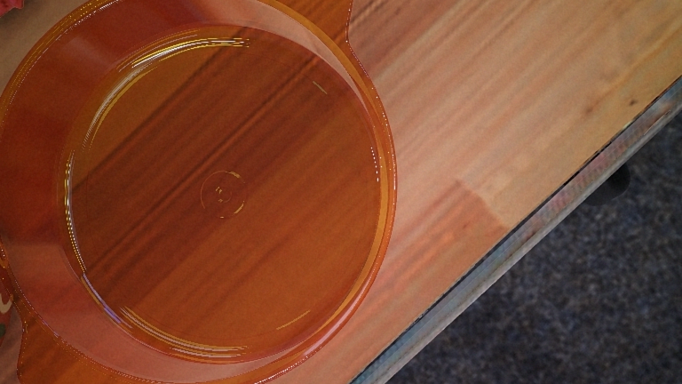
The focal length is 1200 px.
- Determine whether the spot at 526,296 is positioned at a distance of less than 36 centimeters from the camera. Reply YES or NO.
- NO
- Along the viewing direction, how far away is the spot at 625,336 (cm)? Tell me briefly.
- About 77.9 centimeters.
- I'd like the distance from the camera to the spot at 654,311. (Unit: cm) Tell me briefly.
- Depth: 77.8 centimeters.
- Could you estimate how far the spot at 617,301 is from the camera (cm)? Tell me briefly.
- Maybe 78.1 centimeters.
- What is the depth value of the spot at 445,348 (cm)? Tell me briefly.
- Maybe 79.4 centimeters.
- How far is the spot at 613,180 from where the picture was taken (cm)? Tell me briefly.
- Estimated at 52.0 centimeters.
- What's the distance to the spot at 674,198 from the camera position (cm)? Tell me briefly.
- The depth is 78.1 centimeters.
